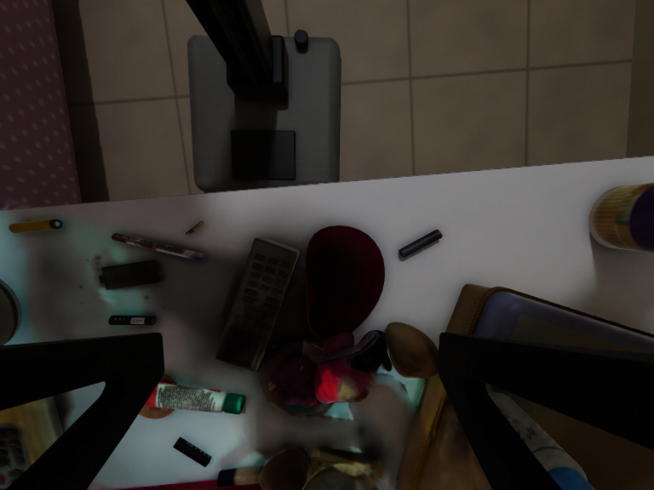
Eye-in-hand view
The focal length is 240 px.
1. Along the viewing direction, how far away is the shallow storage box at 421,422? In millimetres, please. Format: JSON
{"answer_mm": 255}
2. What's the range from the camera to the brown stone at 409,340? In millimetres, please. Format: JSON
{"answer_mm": 232}
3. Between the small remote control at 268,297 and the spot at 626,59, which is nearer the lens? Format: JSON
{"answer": "small remote control at 268,297"}
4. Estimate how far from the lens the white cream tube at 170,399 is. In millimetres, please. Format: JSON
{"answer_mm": 254}
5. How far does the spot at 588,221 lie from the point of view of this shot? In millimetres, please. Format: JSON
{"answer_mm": 253}
